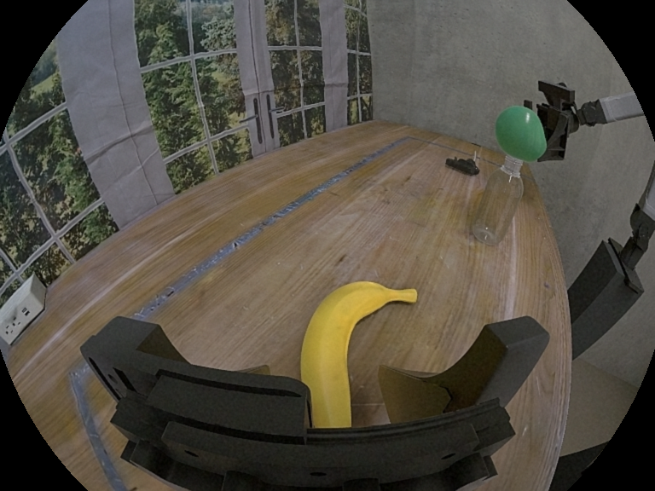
Please compare the spot at [544, 196] and the clear spray bottle @ [510, 193] and say which is nearer to the camera. Answer: the clear spray bottle @ [510, 193]
Please compare the spot at [333, 352] and the green rounded toy @ [515, 137] and say which is nearer to the camera. Answer: the spot at [333, 352]
Please compare the yellow toy banana @ [331, 332] and the spot at [499, 126] and say which is nearer to the camera. Answer: the yellow toy banana @ [331, 332]
Please compare the spot at [356, 198] and the spot at [373, 61] and say which is nearer to the camera. Answer: the spot at [356, 198]
Please compare the spot at [471, 283] and the spot at [226, 84] and say which is nearer to the camera. Answer: the spot at [471, 283]
What is the true 3D distance from the green rounded toy @ [515, 137] to the clear spray bottle @ [510, 193]? A rough figure will do. Don't use digits. Answer: eight centimetres
Work out how far the yellow toy banana @ [331, 332] is from the spot at [356, 198]. A rough figure will do. Don't use digits. Answer: twenty-eight centimetres
